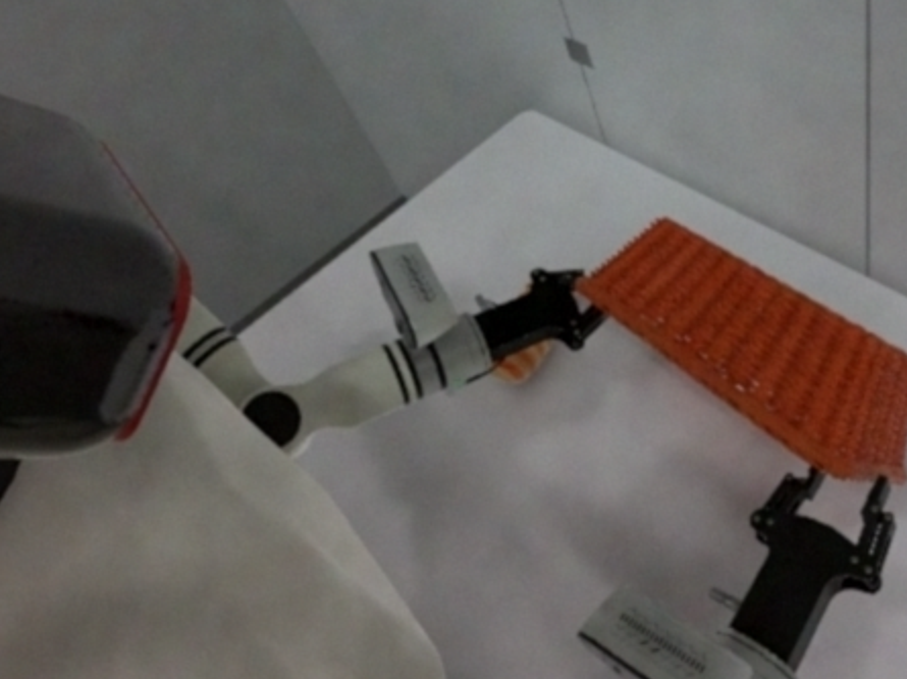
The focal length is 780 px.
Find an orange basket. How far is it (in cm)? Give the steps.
Pixel: (744, 331)
Edges: (727, 405), (794, 289)
Apparent size = √((794 − 727)² + (405 − 289)²) = 134 px
Real size ≈ 10.3 cm
Distance = focal length × real size ÷ apparent size = 780 × 10.3 ÷ 134 = 60.0 cm
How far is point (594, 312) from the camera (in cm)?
72.7
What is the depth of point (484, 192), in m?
1.09
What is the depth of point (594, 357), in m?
0.85
